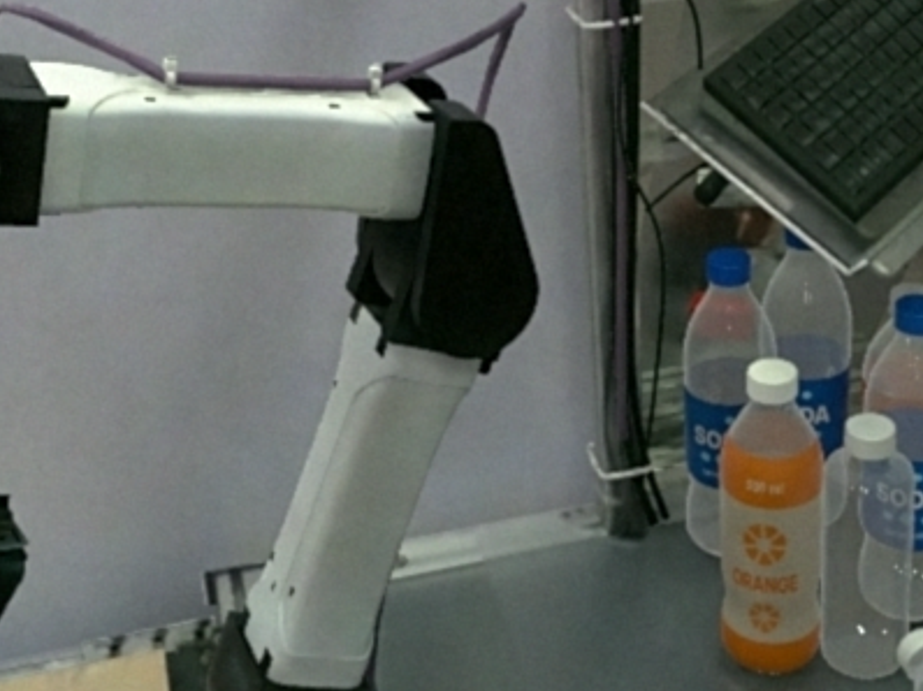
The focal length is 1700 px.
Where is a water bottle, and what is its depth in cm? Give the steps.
Location: (880, 529)
Endpoints: (821, 562), (910, 565)
Span in the image = √((910 - 821)² + (565 - 562)²) = 89 px
Physical span ≈ 5.5 cm
Distance = focal length · physical span / span in the image = 1700 · 5.5 / 89 = 105.1 cm
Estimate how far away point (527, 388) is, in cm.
123.9
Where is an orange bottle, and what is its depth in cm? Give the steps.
Location: (773, 611)
Endpoints: (721, 535), (820, 535)
Span in the image = 820 - 721 = 99 px
Physical span ≈ 6.1 cm
Distance = focal length · physical span / span in the image = 1700 · 6.1 / 99 = 104.7 cm
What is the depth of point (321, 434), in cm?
87.0
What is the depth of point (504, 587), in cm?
119.5
